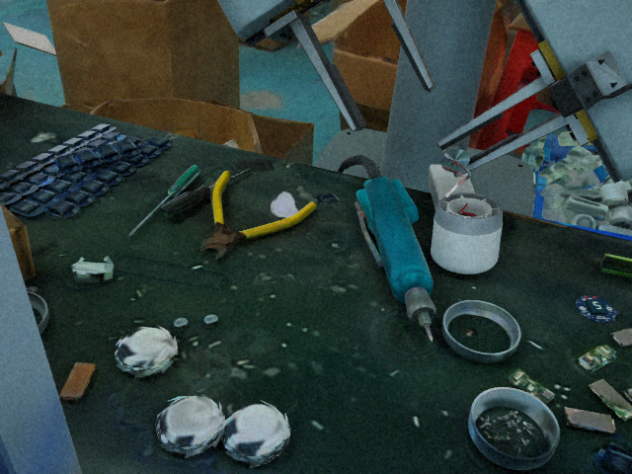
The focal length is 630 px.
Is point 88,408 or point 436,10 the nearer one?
point 88,408

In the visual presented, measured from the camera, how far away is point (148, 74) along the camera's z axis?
5.766ft

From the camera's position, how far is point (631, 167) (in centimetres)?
44.8

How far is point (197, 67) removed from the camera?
1.91 metres

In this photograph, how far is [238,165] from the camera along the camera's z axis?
27.04 inches

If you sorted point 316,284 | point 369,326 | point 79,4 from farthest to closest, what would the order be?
point 79,4 > point 316,284 > point 369,326

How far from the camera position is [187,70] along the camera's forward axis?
1836 millimetres

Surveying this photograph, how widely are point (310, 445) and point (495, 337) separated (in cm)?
17.8

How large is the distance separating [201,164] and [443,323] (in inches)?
13.07

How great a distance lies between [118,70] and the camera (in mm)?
1772

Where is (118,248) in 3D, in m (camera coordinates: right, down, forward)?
(-0.176, 0.010, 0.561)

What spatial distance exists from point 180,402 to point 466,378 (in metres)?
0.20

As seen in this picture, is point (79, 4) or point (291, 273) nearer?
point (291, 273)

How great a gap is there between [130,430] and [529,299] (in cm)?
33.3

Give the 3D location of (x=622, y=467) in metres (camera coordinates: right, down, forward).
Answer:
(0.194, 0.146, 0.397)

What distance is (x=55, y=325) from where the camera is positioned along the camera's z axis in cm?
48.2

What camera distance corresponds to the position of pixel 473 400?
1.452 ft
